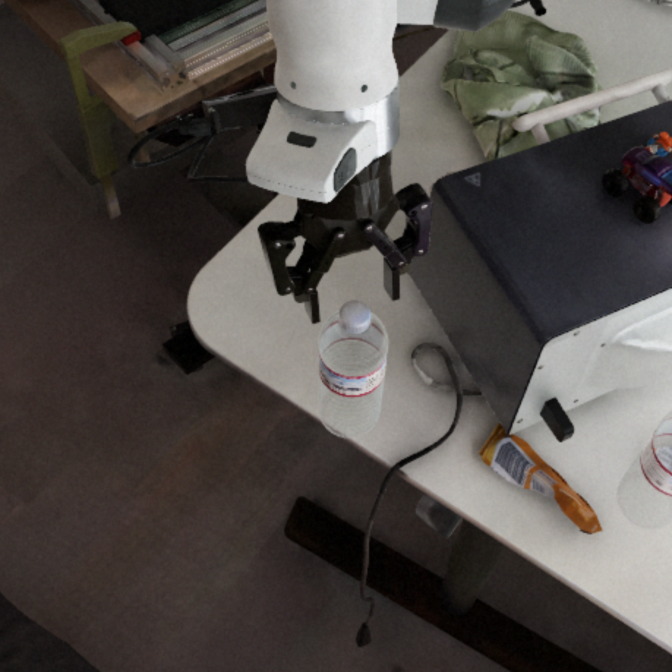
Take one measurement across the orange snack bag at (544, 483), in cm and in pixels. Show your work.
Physical size: about 14.3 cm
Opposite edges: (487, 438), (601, 528)
Size in pixels = sqrt((601 - 487)^2 + (528 - 438)^2) = 145 px
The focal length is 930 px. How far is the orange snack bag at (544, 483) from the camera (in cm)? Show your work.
Depth = focal length * physical size / size in pixels = 930 * 14.3 / 145 = 91.7 cm
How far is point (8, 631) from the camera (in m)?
1.15
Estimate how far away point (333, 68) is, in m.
0.61
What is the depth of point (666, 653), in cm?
161.4
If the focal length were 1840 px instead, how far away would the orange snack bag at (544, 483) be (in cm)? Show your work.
Depth = focal length * physical size / size in pixels = 1840 * 14.3 / 145 = 181.5 cm
